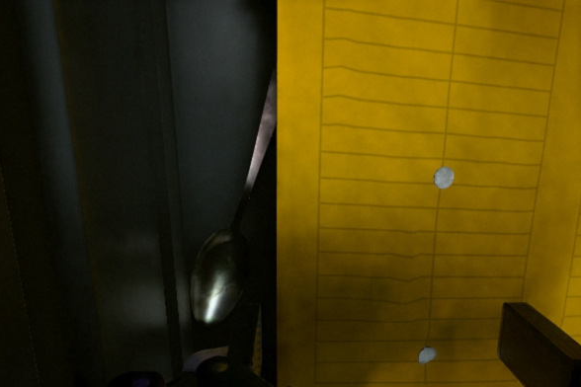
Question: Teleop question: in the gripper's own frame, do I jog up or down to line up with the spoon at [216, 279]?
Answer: Down

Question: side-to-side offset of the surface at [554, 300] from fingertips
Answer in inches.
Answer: Right by 3.4 inches

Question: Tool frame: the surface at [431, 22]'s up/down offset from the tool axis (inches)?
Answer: Up by 4.1 inches

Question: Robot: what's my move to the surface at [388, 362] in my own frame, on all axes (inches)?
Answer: Right by 0.4 inches; down by 1.1 inches; forward by 0.4 inches

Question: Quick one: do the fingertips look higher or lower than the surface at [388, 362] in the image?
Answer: Higher

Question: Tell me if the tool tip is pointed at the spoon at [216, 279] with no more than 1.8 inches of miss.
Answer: No

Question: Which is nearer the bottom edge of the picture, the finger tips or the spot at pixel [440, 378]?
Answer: The spot at pixel [440, 378]

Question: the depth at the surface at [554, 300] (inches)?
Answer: About 7.7 inches

